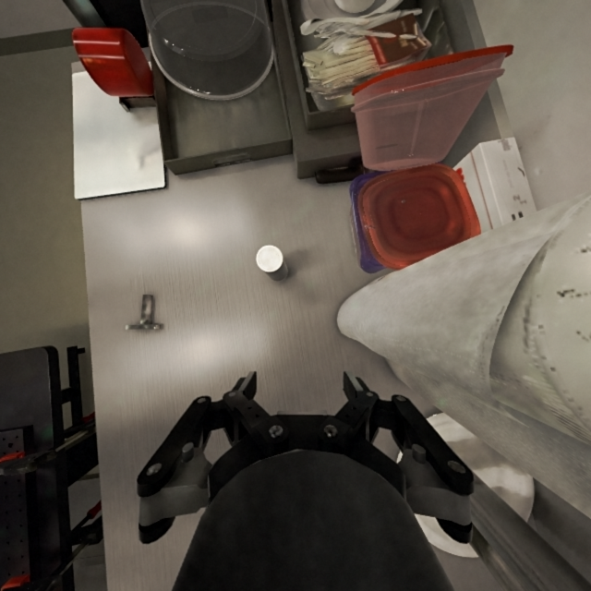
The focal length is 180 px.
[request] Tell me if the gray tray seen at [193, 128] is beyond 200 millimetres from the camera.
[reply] yep
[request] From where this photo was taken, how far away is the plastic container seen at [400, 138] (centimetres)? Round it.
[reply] about 23 centimetres
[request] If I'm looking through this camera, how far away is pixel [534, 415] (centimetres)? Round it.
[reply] about 10 centimetres
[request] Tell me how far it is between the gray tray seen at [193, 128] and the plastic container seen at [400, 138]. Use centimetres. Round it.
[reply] about 42 centimetres
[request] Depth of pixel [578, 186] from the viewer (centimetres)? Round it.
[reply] about 21 centimetres
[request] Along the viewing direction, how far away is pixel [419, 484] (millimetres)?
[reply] about 73 millimetres
